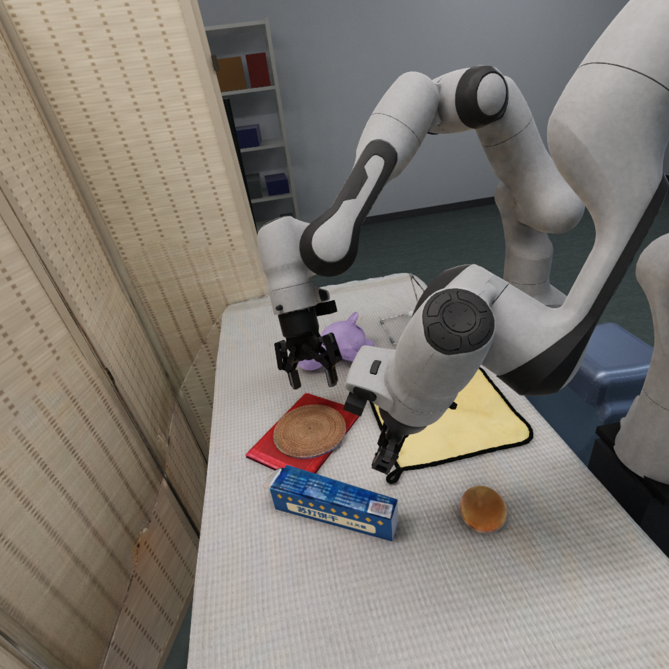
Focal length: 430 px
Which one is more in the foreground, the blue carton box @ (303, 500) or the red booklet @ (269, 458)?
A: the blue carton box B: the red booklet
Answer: A: the blue carton box
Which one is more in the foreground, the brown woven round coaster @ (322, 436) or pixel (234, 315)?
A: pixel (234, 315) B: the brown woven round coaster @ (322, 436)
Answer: B: the brown woven round coaster @ (322, 436)
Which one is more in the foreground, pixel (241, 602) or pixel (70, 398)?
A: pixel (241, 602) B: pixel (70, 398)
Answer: A: pixel (241, 602)
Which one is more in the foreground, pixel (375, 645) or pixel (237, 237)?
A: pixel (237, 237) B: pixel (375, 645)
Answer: B: pixel (375, 645)
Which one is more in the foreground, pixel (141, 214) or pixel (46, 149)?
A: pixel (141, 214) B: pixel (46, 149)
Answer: B: pixel (46, 149)
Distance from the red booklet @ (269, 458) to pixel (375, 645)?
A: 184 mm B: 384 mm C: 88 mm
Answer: B: 384 mm
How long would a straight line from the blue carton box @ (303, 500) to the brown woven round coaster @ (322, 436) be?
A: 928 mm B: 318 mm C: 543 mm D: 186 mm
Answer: D: 186 mm
